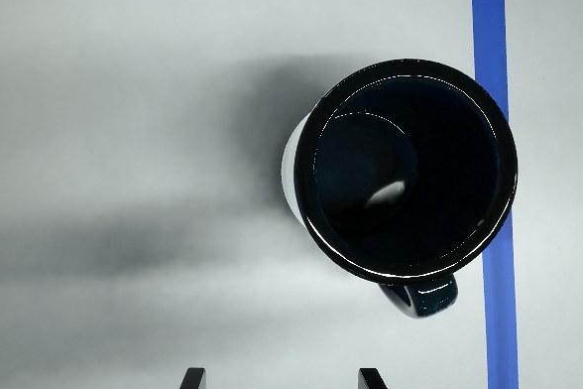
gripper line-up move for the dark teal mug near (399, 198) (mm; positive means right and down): [80, -69]
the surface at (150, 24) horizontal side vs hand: left
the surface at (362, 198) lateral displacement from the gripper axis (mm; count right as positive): 56
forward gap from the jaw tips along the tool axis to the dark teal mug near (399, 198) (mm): 96
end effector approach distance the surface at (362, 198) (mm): 95
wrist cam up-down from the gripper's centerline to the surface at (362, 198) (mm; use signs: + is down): -69
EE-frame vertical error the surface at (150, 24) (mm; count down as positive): -182
